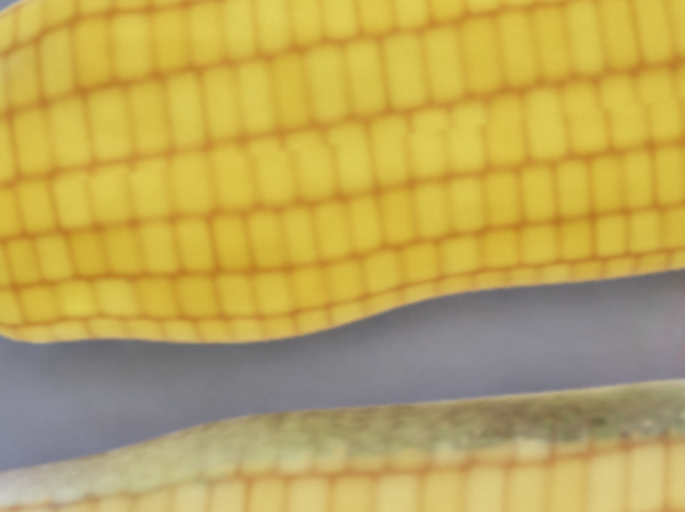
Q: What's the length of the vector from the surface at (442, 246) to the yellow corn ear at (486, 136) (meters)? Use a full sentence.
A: The direct distance between the surface at (442, 246) and the yellow corn ear at (486, 136) works out to 0.017 meters.
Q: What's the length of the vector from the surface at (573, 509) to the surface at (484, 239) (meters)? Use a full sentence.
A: The direct distance between the surface at (573, 509) and the surface at (484, 239) works out to 0.048 meters.
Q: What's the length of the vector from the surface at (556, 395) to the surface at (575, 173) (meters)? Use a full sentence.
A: The direct distance between the surface at (556, 395) and the surface at (575, 173) works out to 0.032 meters.
